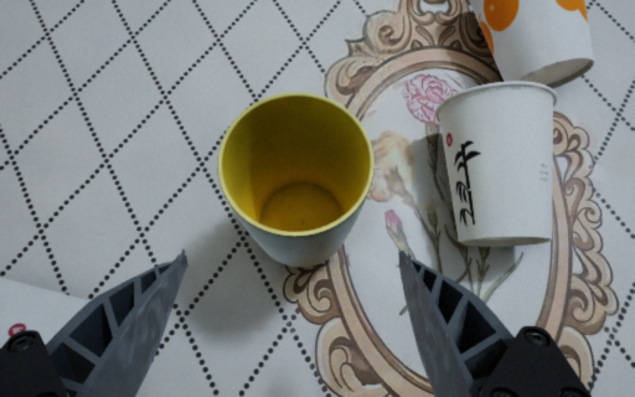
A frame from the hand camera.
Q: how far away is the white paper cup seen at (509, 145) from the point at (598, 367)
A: approx. 15.1 centimeters
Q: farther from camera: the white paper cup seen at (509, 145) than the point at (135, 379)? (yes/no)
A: yes
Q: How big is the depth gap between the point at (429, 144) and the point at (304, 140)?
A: approx. 6.7 centimeters
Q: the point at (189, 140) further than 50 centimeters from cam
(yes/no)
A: no
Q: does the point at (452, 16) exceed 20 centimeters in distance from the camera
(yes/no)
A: yes
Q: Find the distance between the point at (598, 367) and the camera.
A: approx. 27.0 centimeters
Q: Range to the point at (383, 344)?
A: approx. 27.4 centimeters
